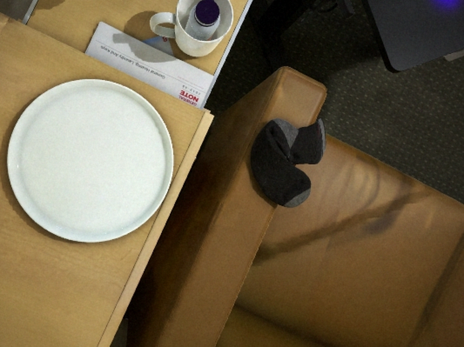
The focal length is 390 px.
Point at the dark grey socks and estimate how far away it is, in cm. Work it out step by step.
Pixel: (269, 158)
Edge pixels: (287, 121), (287, 207)
Apparent size = 207 - 121 = 86 px
Actual size: about 15.4 cm
Distance = focal length * actual size / apparent size = 390 * 15.4 / 86 = 69.8 cm
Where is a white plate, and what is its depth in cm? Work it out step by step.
Pixel: (92, 192)
Edge pixels: (7, 160), (173, 160)
Apparent size = 173 - 7 = 166 px
Actual size: about 26.4 cm
Distance = focal length * actual size / apparent size = 390 * 26.4 / 166 = 62.0 cm
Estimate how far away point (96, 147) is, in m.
0.649
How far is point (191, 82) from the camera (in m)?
0.708
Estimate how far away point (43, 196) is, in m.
0.637
